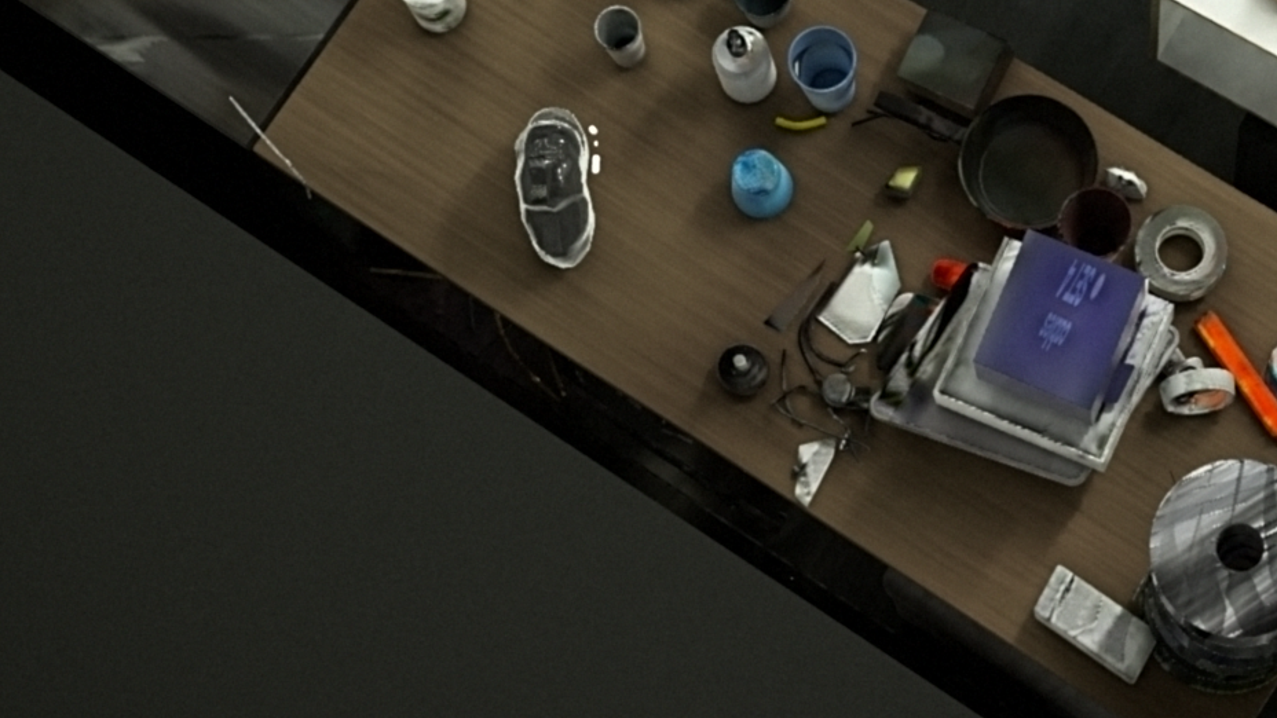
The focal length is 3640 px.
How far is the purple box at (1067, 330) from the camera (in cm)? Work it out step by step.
Physical size ≈ 19.0 cm
Edges: (1037, 403), (1098, 257)
Size in the image = √((1098 - 1037)² + (403 - 257)²) = 158 px
Depth = focal length · physical size / size in the image = 3640 · 19.0 / 158 = 437.7 cm
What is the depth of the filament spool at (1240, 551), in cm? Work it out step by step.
Physical size ≈ 21.2 cm
Edges: (1240, 458), (1240, 646)
Size in the image = 646 - 458 = 188 px
Depth = focal length · physical size / size in the image = 3640 · 21.2 / 188 = 410.5 cm
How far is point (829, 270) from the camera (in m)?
4.585
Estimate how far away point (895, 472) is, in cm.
450.7
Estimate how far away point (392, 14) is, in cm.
472.7
